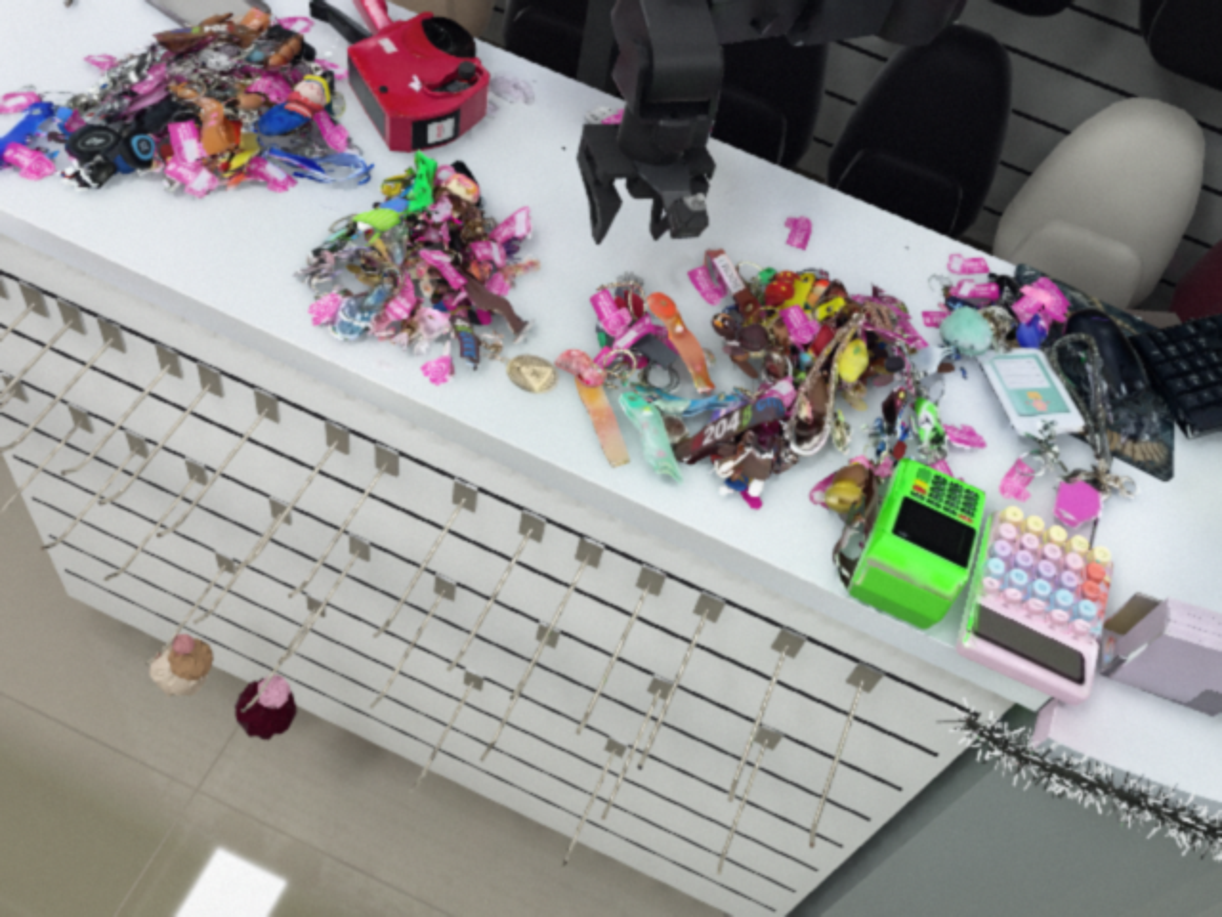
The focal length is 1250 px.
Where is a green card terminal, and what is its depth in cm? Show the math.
Pixel: (942, 518)
Edge pixels: (872, 527), (971, 565)
Span in pixels = sqrt((971 - 872)**2 + (565 - 527)**2) = 106 px
Actual span ~ 8.6 cm
Distance = focal length * actual span / span in pixels = 1250 * 8.6 / 106 = 101.4 cm
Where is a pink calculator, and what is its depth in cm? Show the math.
Pixel: (1039, 602)
Edge pixels: (970, 587), (1103, 621)
Span in pixels = sqrt((1103 - 970)**2 + (621 - 587)**2) = 137 px
Actual span ~ 11.6 cm
Distance = focal length * actual span / span in pixels = 1250 * 11.6 / 137 = 105.8 cm
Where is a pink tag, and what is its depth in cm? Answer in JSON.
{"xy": [1072, 509], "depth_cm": 114.3}
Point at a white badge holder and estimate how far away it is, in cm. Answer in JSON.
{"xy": [1024, 404], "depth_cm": 118.4}
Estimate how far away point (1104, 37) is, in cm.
225.9
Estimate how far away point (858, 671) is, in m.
1.192
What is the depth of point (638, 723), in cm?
149.2
